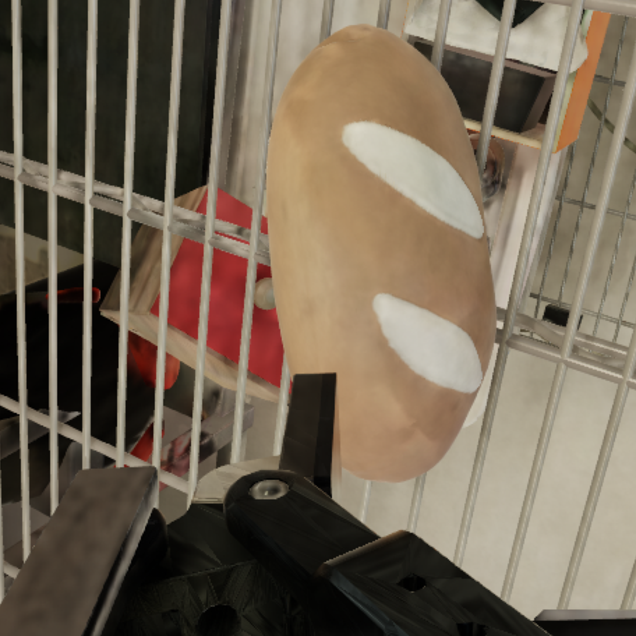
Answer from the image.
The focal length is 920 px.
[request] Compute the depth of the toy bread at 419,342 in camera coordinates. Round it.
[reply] 26 centimeters.
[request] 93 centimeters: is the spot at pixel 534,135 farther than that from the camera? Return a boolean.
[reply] False
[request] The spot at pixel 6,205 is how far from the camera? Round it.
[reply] 96 centimeters.
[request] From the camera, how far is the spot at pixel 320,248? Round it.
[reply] 25 centimeters.
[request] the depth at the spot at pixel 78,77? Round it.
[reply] 86 centimeters.
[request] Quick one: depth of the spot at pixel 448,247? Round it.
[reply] 26 centimeters.
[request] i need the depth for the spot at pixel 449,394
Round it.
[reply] 27 centimeters.
